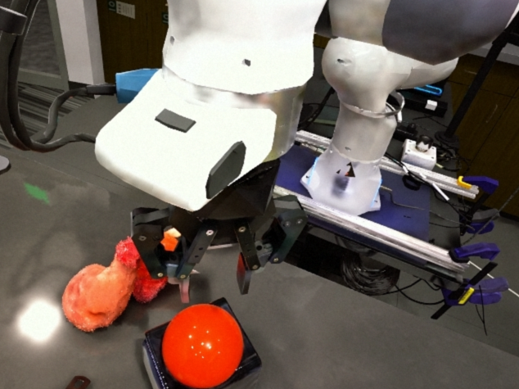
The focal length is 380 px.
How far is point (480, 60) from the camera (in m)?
1.76
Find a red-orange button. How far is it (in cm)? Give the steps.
Location: (175, 353)
Opposite edges: (148, 375), (249, 339)
Apparent size = √((249 − 148)² + (375 − 339)²) = 107 px
Actual size ≈ 12.1 cm
Depth = focal length × actual size / apparent size = 380 × 12.1 / 107 = 43.0 cm
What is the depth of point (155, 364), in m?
0.42
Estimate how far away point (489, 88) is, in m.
1.81
